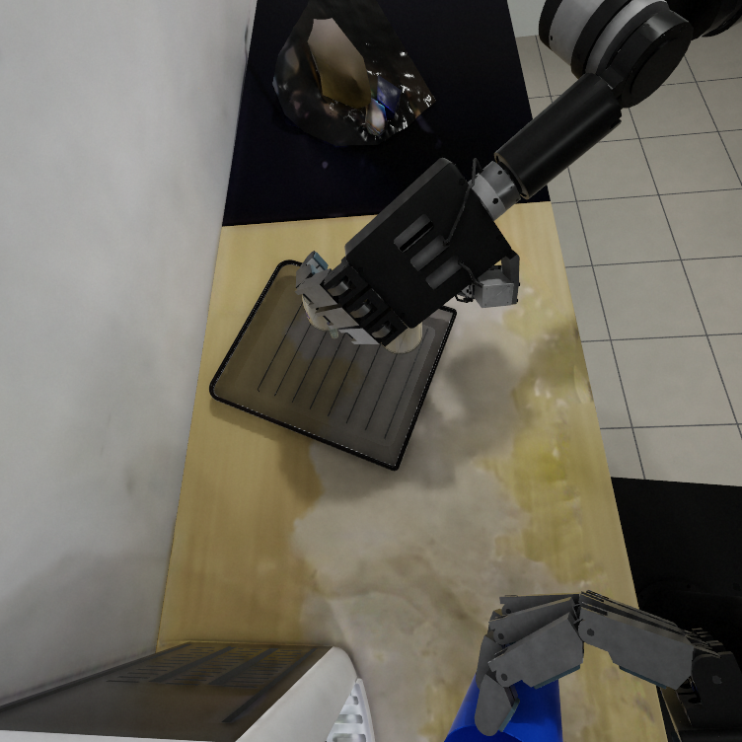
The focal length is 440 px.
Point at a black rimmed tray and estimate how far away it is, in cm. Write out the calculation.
Location: (345, 408)
Opposite edges: (244, 322), (428, 391)
Span in the image = √((428 - 244)² + (391 - 322)²) = 197 px
True span ≈ 31.7 cm
Depth = focal length × true span / span in the image = 440 × 31.7 / 197 = 70.8 cm
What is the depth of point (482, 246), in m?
0.406
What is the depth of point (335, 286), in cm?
41.3
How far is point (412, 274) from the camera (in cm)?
41.5
